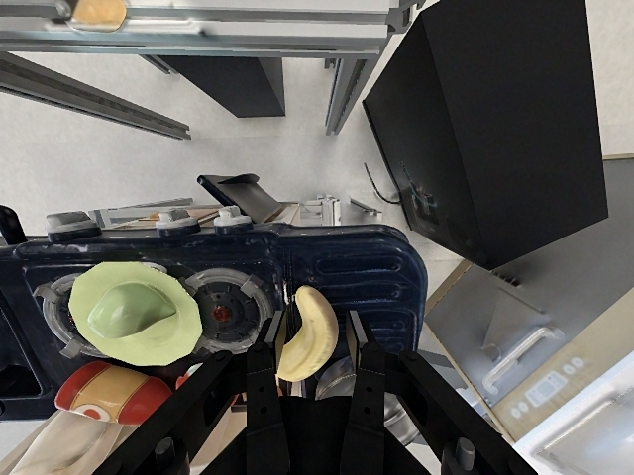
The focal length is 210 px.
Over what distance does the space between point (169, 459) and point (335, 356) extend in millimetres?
147

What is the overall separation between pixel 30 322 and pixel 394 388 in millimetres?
300

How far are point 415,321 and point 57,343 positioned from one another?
0.321 meters

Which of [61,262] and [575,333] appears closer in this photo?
[61,262]

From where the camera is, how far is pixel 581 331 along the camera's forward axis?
41.0cm

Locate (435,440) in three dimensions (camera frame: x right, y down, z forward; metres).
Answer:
(0.049, 0.084, 0.088)

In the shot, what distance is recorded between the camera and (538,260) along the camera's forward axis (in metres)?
0.542

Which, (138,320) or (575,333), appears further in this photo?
(575,333)

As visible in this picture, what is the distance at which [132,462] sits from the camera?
0.218 ft

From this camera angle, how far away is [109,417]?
17.0 cm

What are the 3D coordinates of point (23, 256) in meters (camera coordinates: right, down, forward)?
(-0.234, 0.015, 0.168)

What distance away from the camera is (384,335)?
195mm

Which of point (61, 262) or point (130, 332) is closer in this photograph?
point (130, 332)

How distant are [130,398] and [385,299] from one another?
229 millimetres

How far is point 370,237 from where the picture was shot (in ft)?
0.552

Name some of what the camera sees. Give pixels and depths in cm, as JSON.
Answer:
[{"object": "yellow banana", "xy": [319, 345], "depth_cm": 15.6}, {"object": "red ketchup bottle", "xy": [113, 390], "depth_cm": 17.6}, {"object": "green fruit", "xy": [143, 309], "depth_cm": 14.3}, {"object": "stove knob", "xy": [59, 220], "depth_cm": 16.8}]

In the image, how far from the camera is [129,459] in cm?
6.7

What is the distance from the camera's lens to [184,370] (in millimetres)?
202
